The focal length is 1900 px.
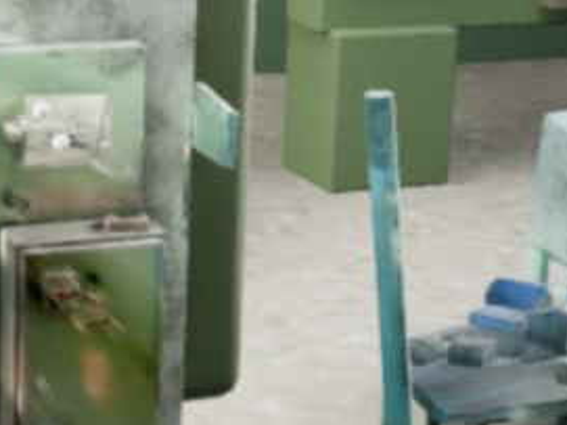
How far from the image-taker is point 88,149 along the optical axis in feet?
13.862

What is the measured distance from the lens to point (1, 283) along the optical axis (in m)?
4.217

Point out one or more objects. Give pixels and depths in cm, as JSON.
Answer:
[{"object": "green cabinet door", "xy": [114, 352], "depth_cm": 421.8}, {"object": "electrical cabinet", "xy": [34, 241], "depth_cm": 410.0}]

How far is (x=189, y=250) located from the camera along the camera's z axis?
4607 mm

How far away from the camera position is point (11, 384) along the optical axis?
418.1 centimetres

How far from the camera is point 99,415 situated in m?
4.244

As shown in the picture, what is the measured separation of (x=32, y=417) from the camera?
4.174m

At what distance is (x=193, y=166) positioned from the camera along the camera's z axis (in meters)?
4.551
